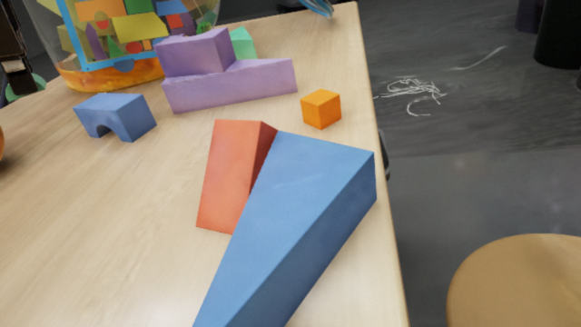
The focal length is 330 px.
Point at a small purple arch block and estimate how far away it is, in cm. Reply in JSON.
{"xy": [208, 50], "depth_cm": 34.9}
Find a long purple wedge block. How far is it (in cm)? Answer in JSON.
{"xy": [240, 80], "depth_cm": 36.6}
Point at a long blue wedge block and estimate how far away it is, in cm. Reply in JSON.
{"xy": [337, 183], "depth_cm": 17.6}
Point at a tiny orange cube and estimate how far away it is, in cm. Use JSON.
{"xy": [326, 111], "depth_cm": 29.2}
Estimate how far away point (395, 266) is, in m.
0.172
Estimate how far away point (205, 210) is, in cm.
22.3
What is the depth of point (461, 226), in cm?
142.1
